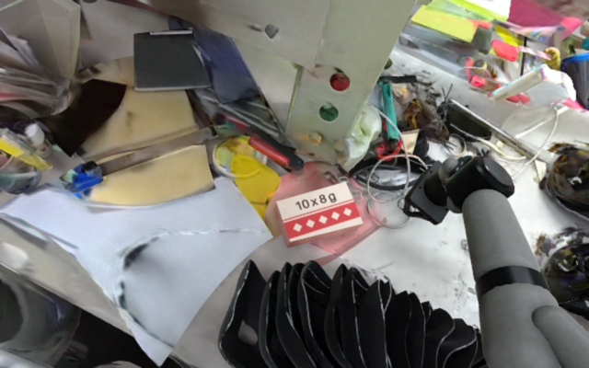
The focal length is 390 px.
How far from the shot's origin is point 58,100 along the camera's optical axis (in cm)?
74.9

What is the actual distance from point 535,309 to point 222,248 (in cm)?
46.3

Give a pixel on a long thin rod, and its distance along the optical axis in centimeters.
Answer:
(502, 132), 87.4 centimeters

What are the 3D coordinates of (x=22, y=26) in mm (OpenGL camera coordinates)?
(-457, 265, -654)

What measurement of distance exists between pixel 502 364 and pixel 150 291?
49.9 centimetres

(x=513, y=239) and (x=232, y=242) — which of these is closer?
(x=513, y=239)

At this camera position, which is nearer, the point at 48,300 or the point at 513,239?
the point at 513,239

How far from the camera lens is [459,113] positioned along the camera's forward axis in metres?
0.88

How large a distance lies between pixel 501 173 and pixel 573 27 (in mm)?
628

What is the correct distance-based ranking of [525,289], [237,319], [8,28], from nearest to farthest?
[525,289], [237,319], [8,28]

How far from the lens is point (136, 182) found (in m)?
0.67

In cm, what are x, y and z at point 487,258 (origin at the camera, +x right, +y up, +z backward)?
(19.3, -7.5, -38.9)

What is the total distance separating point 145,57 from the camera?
0.75 meters

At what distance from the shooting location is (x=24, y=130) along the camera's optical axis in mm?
655

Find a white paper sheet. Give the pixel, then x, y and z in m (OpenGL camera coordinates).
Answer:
[146, 271], at (-0.238, -0.142, -0.627)

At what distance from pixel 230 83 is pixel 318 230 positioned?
34.7 centimetres

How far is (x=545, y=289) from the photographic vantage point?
1.152ft

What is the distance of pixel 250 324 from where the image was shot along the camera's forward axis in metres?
0.61

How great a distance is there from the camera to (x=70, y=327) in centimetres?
74.6

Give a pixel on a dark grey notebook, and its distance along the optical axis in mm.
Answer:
[167,51], 758 mm
